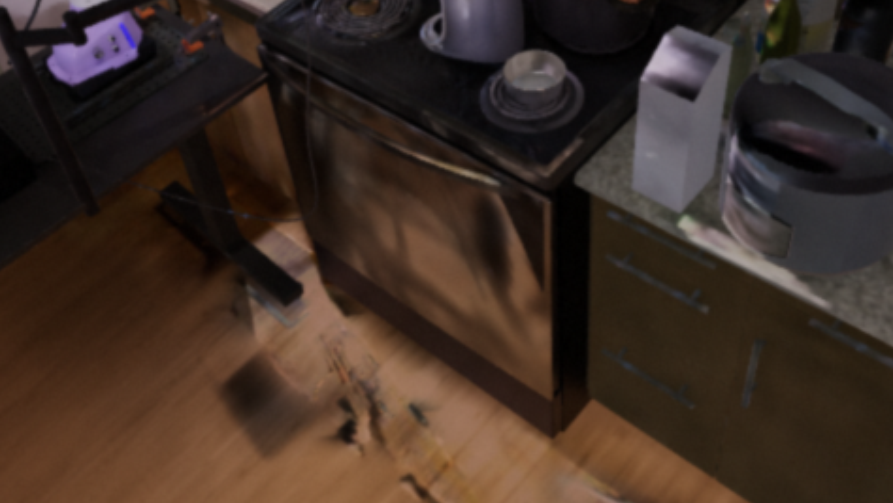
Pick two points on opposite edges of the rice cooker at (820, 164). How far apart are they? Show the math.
Physical size ≈ 33.0 cm
Endpoints: (786, 269), (857, 56)
Apparent size = √((857 - 786)² + (269 - 56)²) = 225 px
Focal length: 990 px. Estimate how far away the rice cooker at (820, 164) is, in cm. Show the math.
Depth = focal length × physical size / apparent size = 990 × 33.0 / 225 = 145.2 cm
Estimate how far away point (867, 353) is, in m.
1.481
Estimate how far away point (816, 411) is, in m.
1.704
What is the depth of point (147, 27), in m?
2.373
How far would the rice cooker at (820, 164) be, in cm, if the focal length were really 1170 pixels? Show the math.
Depth = focal length × physical size / apparent size = 1170 × 33.0 / 225 = 171.6 cm
